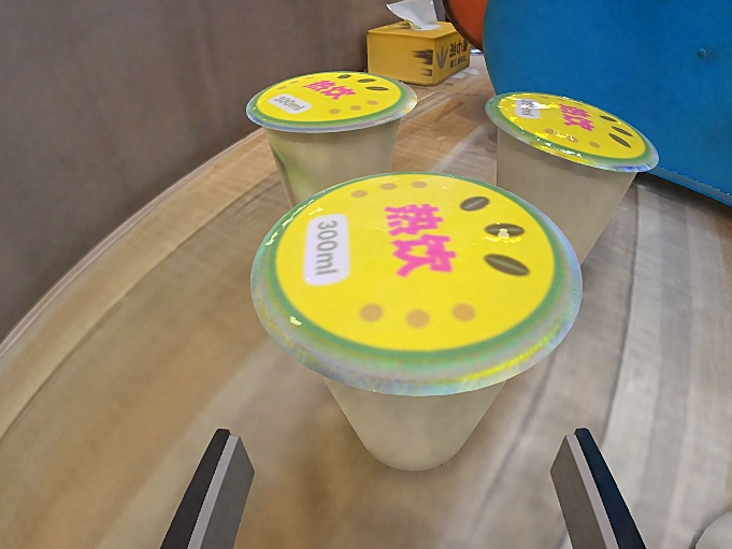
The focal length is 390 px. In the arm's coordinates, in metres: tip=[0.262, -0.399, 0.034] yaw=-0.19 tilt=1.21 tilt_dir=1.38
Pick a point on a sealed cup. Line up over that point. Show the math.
Sealed cup: at (440, 251)
Spot straight below the gripper: (402, 506)
Error right in the picture ≈ 0.011 m
Error up in the picture ≈ 0.046 m
Picture right, in the arm's axes = (cos(yaw), sin(yaw)) = (cos(-0.19), sin(-0.19)) = (0.982, -0.189)
Picture up, in the arm's axes = (-sin(yaw), cos(yaw)) = (0.189, 0.982)
Move = error right · picture right + error up · picture up = 0.011 · (0.982, -0.189) + 0.046 · (0.189, 0.982) = (0.019, 0.043) m
Target = tip + move = (0.262, -0.399) + (0.019, 0.043) = (0.281, -0.356) m
Length of the move = √(0.019² + 0.043²) = 0.047 m
Already lined up (within 0.02 m)? 0.047 ≥ 0.02, so no
